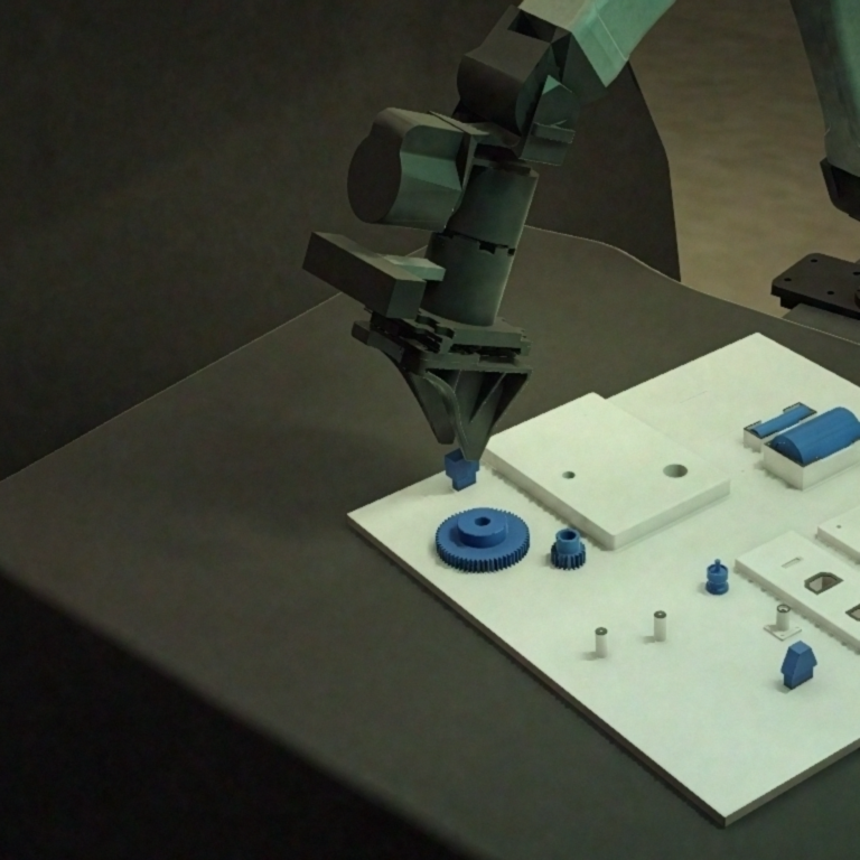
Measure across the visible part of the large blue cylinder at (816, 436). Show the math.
Actual size: about 3.0 cm
Edges: (808, 419), (826, 457)
Size in pixels = sqrt((826 - 808)^2 + (457 - 419)^2) = 42 px
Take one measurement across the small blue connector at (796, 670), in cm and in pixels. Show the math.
Actual size: about 2.9 cm
Edges: (790, 689), (806, 645)
Size in pixels = sqrt((806 - 790)^2 + (689 - 645)^2) = 47 px
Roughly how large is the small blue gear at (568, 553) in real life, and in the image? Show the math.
Actual size: about 2.7 cm
Edges: (568, 528), (568, 569)
Size in pixels = 569 - 528 = 41 px
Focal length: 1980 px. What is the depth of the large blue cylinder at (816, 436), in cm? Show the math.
Distance = focal length * actual size / size in pixels = 1980 * 3.0 / 42 = 141.4 cm
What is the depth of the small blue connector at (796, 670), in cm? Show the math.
Distance = focal length * actual size / size in pixels = 1980 * 2.9 / 47 = 122.2 cm
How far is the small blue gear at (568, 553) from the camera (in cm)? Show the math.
Distance = focal length * actual size / size in pixels = 1980 * 2.7 / 41 = 130.4 cm
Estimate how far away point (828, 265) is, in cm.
162.7
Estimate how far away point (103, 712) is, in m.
1.319
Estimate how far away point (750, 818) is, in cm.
110.3
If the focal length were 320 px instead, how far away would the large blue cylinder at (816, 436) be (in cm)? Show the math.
Distance = focal length * actual size / size in pixels = 320 * 3.0 / 42 = 22.9 cm
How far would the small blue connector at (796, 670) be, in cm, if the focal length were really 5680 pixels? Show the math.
Distance = focal length * actual size / size in pixels = 5680 * 2.9 / 47 = 350.5 cm
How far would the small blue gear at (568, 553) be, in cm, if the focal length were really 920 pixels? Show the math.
Distance = focal length * actual size / size in pixels = 920 * 2.7 / 41 = 60.6 cm
